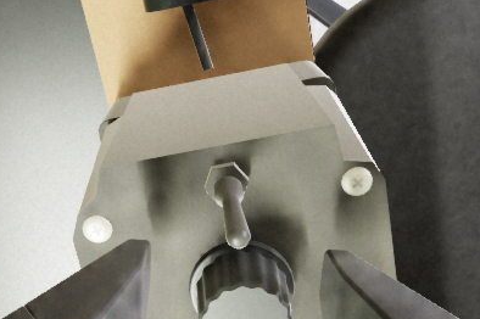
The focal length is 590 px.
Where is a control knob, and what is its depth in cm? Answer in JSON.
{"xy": [247, 318], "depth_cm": 10.9}
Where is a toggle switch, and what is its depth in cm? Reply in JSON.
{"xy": [224, 189], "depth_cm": 10.9}
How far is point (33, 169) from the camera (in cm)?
23.0
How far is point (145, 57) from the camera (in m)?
0.208
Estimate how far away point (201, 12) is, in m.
0.203
